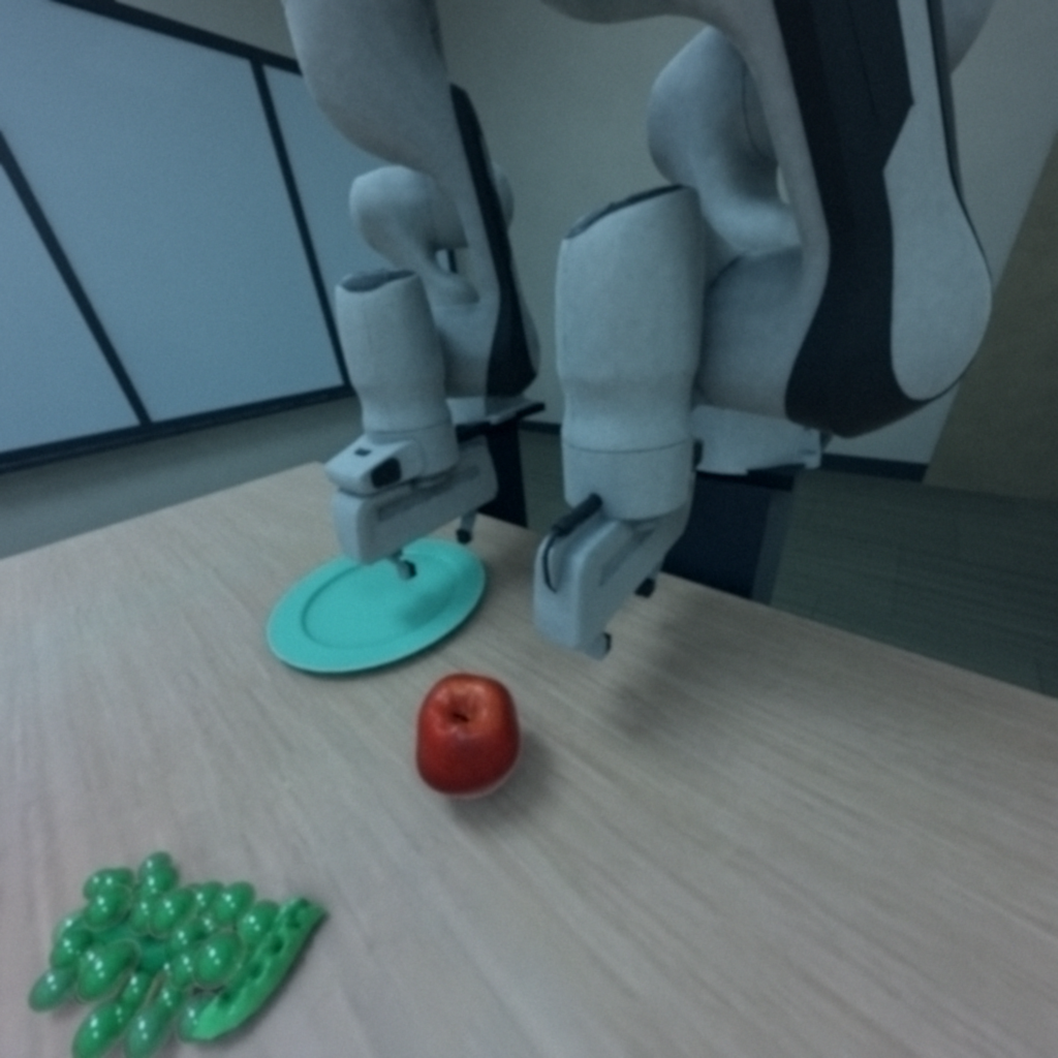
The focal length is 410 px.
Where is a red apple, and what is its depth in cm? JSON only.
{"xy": [470, 753], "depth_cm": 24.6}
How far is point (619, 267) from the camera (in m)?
0.207
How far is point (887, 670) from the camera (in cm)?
34.2
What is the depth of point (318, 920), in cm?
23.1
